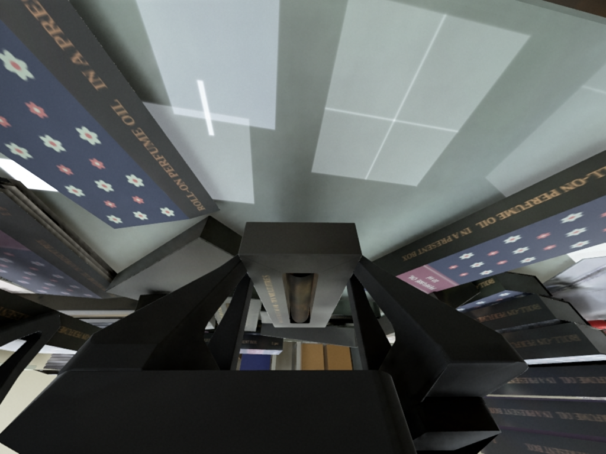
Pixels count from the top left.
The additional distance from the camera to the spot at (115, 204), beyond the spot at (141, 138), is three centimetres.
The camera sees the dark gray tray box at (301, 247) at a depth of nine centimetres.
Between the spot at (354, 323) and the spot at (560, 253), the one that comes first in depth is the spot at (354, 323).
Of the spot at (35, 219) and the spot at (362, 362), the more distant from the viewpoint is the spot at (35, 219).
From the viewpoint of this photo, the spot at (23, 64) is six centimetres away.
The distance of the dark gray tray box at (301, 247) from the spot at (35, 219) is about eighteen centimetres.
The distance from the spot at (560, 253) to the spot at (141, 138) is twenty-six centimetres.
